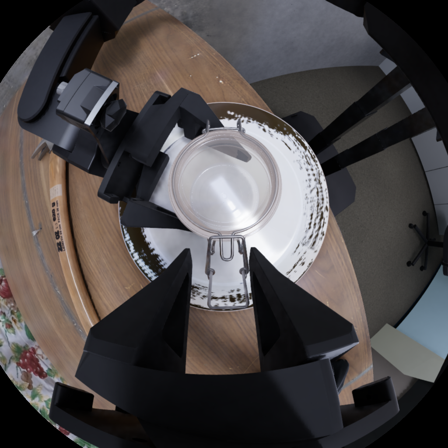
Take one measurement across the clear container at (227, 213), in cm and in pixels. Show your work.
Actual span ≈ 6.6 cm
Edge pixels: (187, 228), (281, 194)
Span in pixels = √((281 − 187)² + (228 − 194)²) = 100 px
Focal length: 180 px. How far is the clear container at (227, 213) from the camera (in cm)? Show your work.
Depth = focal length × actual span / span in pixels = 180 × 6.6 / 100 = 11.9 cm
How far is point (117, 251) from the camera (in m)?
0.220
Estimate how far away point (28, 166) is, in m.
0.216
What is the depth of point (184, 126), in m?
0.154
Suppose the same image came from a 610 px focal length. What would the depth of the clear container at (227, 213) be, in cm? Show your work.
Depth = focal length × actual span / span in pixels = 610 × 6.6 / 100 = 40.3 cm
